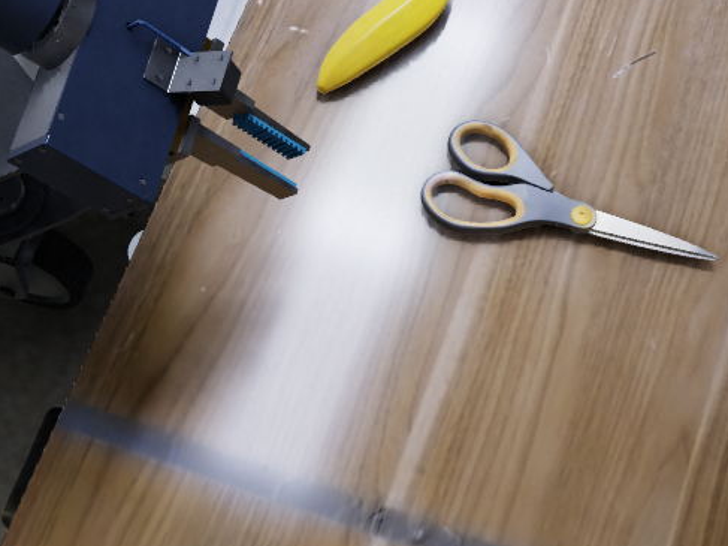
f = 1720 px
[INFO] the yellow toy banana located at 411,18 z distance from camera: 118.8 centimeters
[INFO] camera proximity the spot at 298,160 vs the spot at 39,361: the spot at 298,160
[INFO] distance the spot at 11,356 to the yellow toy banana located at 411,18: 99.1 centimeters
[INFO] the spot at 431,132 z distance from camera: 118.8 centimeters
